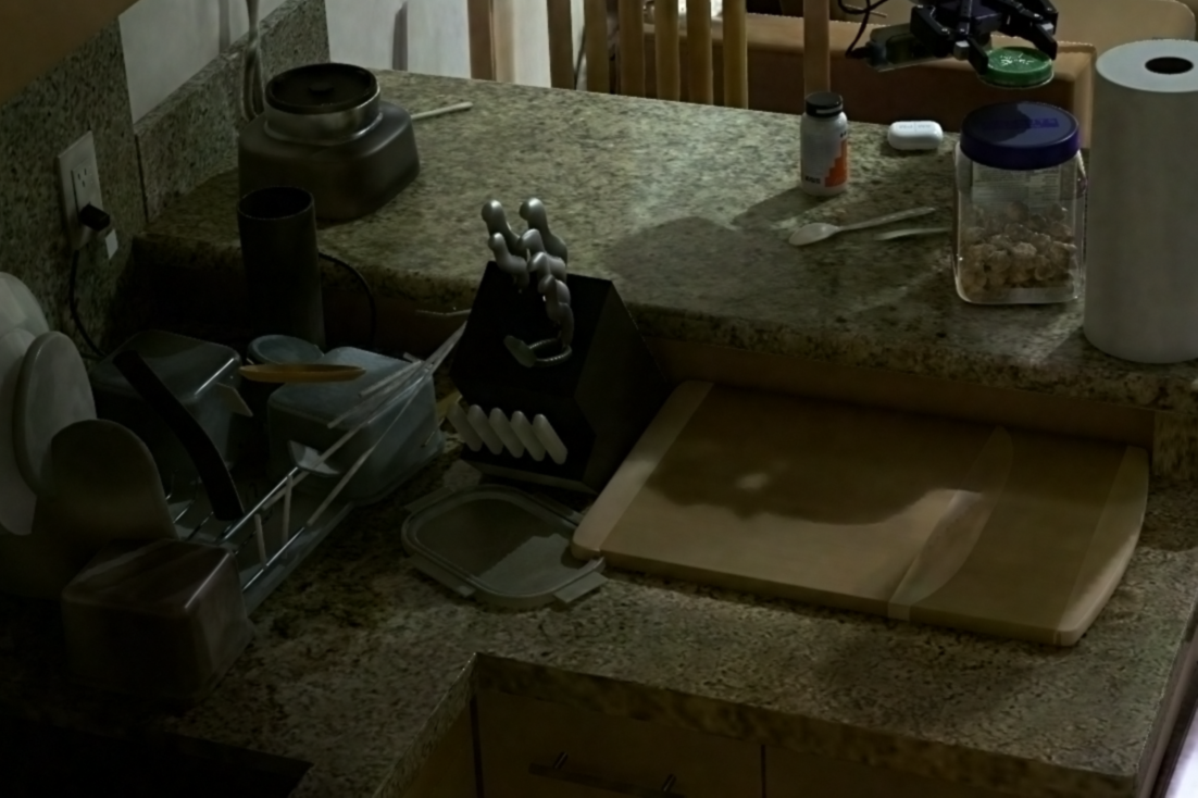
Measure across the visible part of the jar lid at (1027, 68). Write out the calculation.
True size ≈ 6.4 cm
Opposite edges: (987, 68), (1052, 68)
Apparent size = 1052 − 987 = 65 px
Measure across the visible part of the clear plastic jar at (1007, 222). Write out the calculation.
True size ≈ 12.9 cm
Opposite edges: (952, 221), (1083, 224)
Apparent size = √((1083 − 952)² + (224 − 221)²) = 131 px
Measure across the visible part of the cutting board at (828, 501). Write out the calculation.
True size ≈ 49.7 cm
Opposite edges: (619, 466), (1133, 552)
Apparent size = √((1133 − 619)² + (552 − 466)²) = 521 px
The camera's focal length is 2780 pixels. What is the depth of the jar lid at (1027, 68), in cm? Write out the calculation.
Depth = focal length × true size / apparent size = 2780 × 6.4 / 65 = 273.7 cm
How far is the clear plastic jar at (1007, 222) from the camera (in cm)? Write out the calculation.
Depth = focal length × true size / apparent size = 2780 × 12.9 / 131 = 273.8 cm
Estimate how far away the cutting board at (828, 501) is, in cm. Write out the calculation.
Depth = focal length × true size / apparent size = 2780 × 49.7 / 521 = 265.2 cm
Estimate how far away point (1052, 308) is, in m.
2.75
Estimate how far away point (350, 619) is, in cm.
253.9
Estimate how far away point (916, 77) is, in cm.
401.9
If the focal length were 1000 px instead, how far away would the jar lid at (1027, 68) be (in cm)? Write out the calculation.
Depth = focal length × true size / apparent size = 1000 × 6.4 / 65 = 98.5 cm
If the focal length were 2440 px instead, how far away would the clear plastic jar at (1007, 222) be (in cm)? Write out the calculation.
Depth = focal length × true size / apparent size = 2440 × 12.9 / 131 = 240.3 cm
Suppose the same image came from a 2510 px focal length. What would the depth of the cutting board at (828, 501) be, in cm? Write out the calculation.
Depth = focal length × true size / apparent size = 2510 × 49.7 / 521 = 239.4 cm
